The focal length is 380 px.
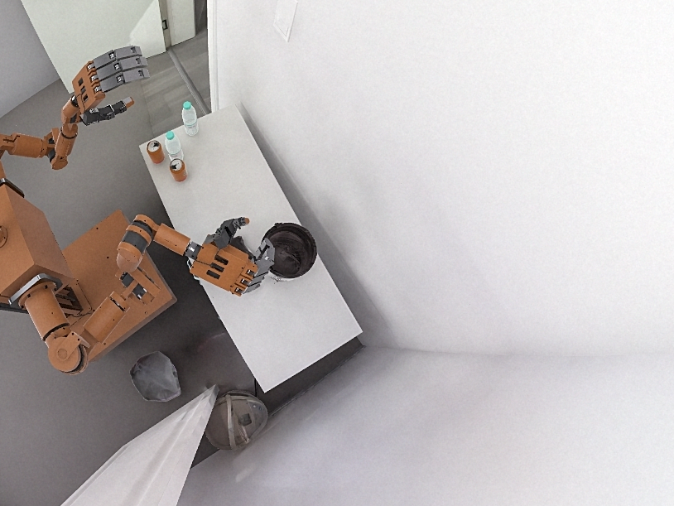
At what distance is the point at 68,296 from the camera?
5.229 ft

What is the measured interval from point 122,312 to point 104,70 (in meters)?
0.709

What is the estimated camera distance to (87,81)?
0.836 m

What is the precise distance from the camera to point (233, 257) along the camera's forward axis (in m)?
0.936

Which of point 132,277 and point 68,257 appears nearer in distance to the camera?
point 132,277

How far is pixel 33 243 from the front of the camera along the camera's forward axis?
0.874 meters

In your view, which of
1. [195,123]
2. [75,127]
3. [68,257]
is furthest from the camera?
[68,257]

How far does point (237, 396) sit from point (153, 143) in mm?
1276

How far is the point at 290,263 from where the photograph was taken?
5.126 feet

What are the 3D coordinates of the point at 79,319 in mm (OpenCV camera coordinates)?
(-1342, 348, 1625)

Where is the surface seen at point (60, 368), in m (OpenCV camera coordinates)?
(-0.742, 0.310, 0.791)

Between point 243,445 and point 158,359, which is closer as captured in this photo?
point 243,445

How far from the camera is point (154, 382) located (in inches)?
70.99

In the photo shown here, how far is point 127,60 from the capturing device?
84.6 centimetres

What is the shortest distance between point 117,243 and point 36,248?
929 millimetres

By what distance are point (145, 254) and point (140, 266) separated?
66mm

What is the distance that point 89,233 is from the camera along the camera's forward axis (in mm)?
1734
